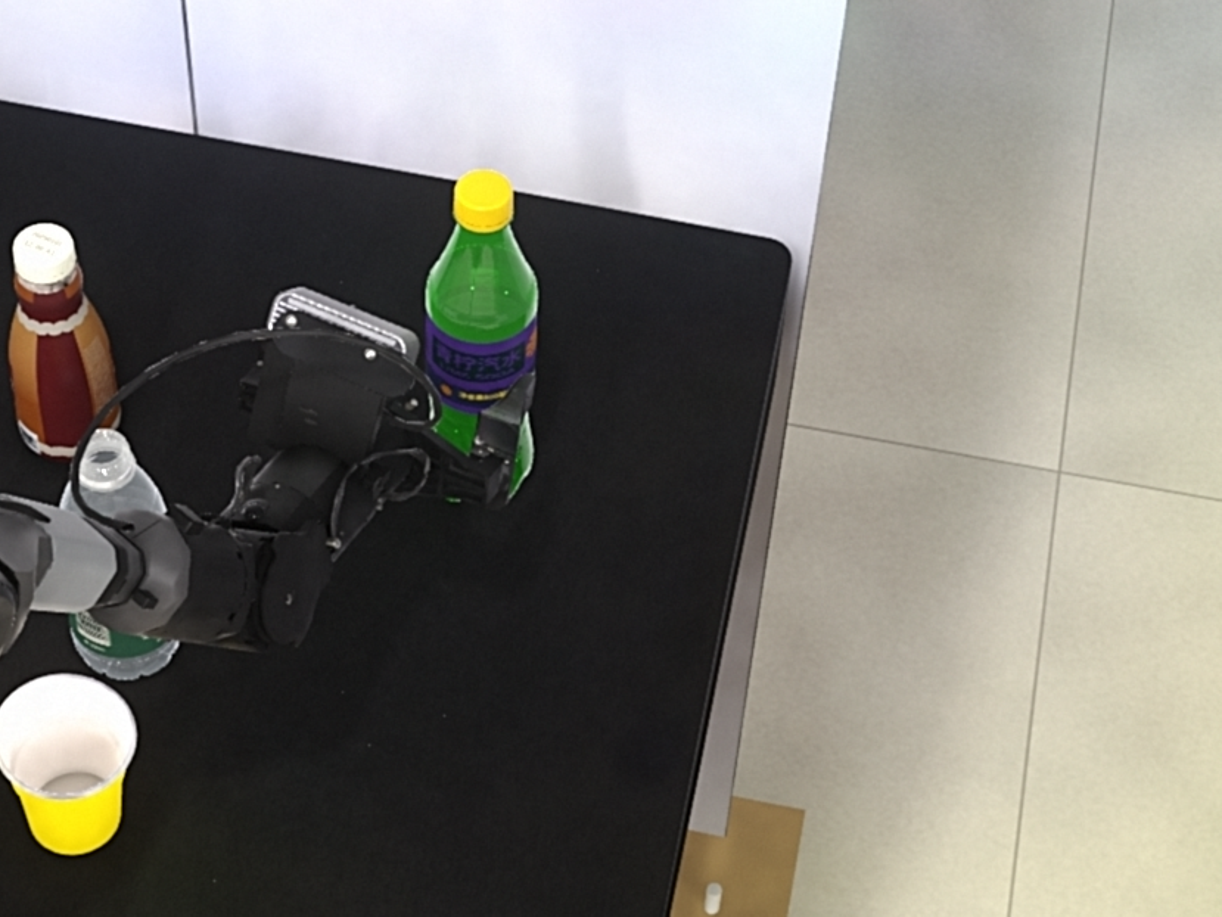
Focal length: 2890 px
(1) Exceeds 0.1 m in width: the yellow cup at [47, 761]? Yes or no?
Solution: no
(2) Could you estimate how far the brown coffee bottle at [72, 339] is from the camera? In m, please.
Solution: around 1.63 m
(3) If I'm looking through this camera, how far away is the yellow cup at [47, 761]? In m, please.
Solution: around 1.55 m
